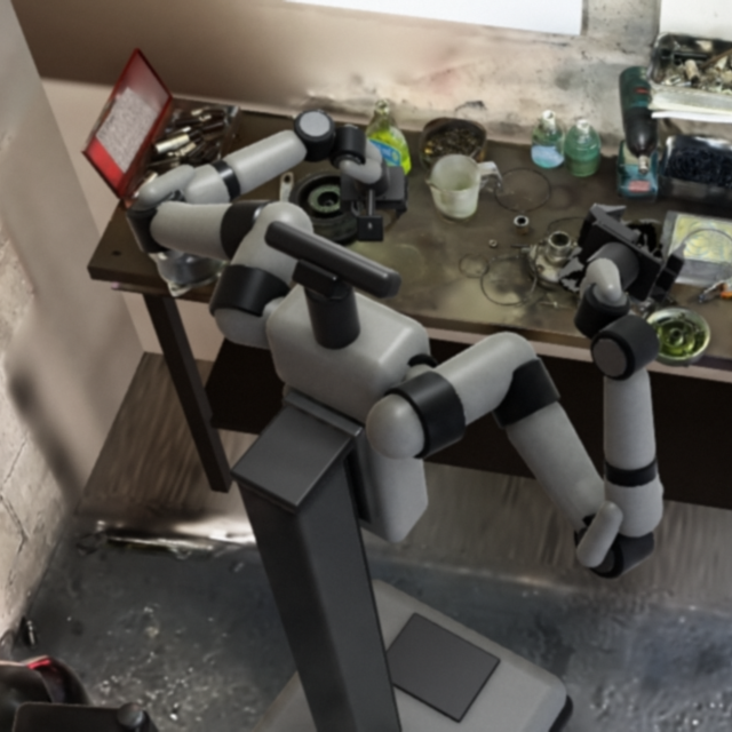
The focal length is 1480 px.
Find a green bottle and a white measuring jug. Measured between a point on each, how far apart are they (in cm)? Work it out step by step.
Green bottle: at (551, 153), depth: about 264.2 cm
White measuring jug: at (462, 193), depth: about 252.7 cm
Gap across the image: about 17.6 cm
Depth gap = 264.2 - 252.7 = 11.5 cm
Total distance = sqrt(gap across the image^2 + depth gap^2) = sqrt(17.6^2 + 11.5^2) = 21.0 cm
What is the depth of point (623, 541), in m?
1.833
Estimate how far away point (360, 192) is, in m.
2.390
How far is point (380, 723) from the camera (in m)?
2.502
